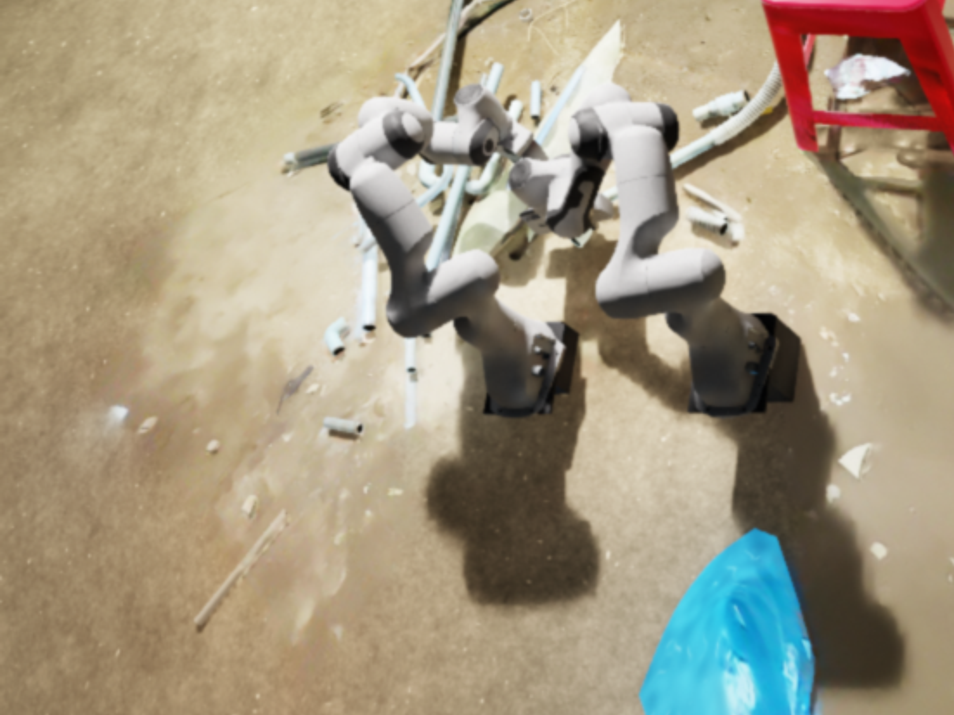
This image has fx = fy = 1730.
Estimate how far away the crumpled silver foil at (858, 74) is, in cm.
369.2
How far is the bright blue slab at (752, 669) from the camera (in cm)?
354.4
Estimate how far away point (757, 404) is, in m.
3.408
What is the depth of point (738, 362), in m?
3.383
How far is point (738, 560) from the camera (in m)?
3.453
